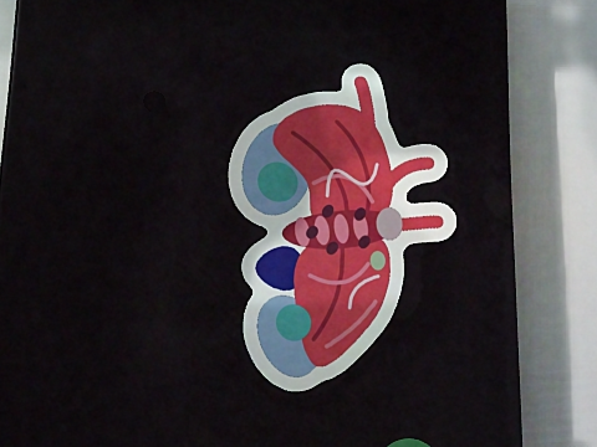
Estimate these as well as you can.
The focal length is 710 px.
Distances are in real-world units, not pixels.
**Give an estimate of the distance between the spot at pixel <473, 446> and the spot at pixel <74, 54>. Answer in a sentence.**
The estimated distance from the spot at pixel <74, 54> to the spot at pixel <473, 446> is 8.7 centimetres.

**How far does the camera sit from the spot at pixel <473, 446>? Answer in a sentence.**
In camera coordinates, the spot at pixel <473, 446> has a depth of 10.4 centimetres.

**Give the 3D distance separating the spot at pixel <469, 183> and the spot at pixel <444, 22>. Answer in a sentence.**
A string stretched from the spot at pixel <469, 183> to the spot at pixel <444, 22> would measure 2.7 centimetres.

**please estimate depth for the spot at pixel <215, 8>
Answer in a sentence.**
The spot at pixel <215, 8> appears at a camera distance of 11.7 centimetres.

